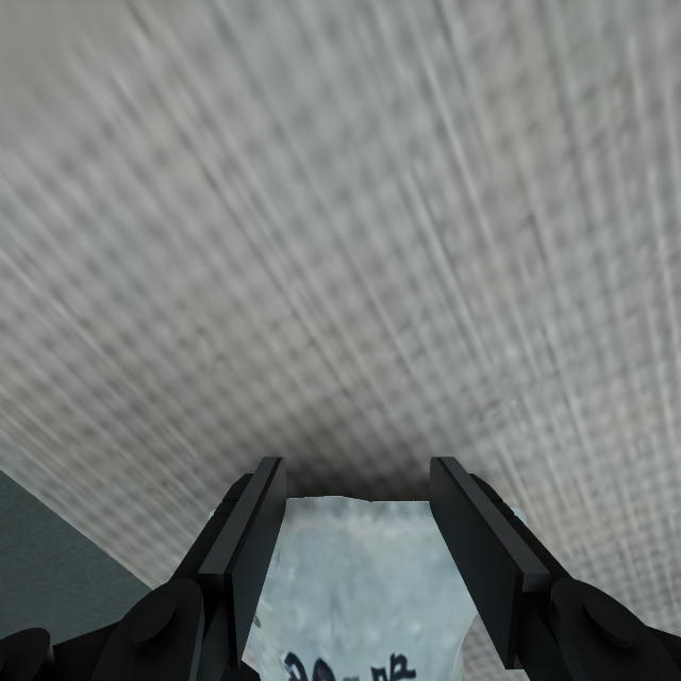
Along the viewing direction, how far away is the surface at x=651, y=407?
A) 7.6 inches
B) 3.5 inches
B
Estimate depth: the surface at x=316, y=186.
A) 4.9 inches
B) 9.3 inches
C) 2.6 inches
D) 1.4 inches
C
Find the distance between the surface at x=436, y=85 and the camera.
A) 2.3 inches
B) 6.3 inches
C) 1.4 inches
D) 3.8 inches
A
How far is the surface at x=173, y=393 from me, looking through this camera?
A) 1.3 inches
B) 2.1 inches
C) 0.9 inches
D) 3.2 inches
D
